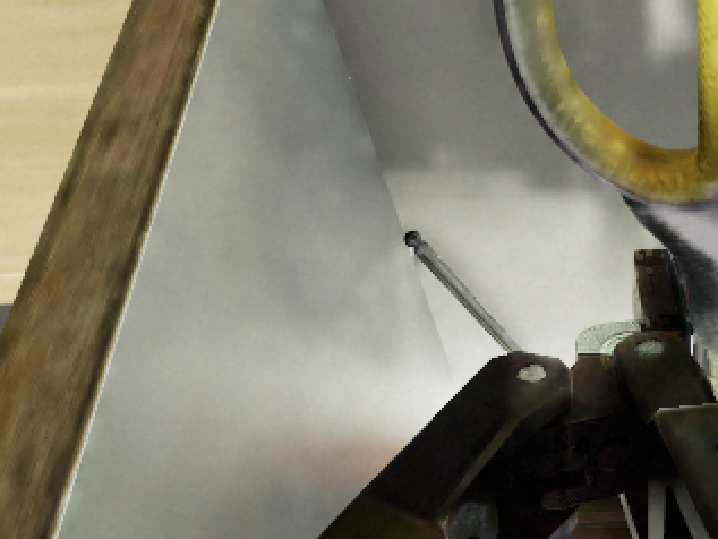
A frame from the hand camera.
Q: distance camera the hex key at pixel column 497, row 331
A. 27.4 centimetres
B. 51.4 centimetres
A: A
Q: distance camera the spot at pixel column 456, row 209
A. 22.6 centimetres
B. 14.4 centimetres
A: A
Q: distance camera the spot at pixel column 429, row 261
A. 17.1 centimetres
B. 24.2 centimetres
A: B
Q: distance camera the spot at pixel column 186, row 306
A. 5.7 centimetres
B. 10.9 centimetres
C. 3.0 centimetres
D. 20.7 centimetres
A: B
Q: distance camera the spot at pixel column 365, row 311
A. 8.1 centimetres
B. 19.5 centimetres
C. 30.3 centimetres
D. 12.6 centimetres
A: B
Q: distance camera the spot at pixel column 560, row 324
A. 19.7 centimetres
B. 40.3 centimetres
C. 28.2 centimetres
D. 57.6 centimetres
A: C
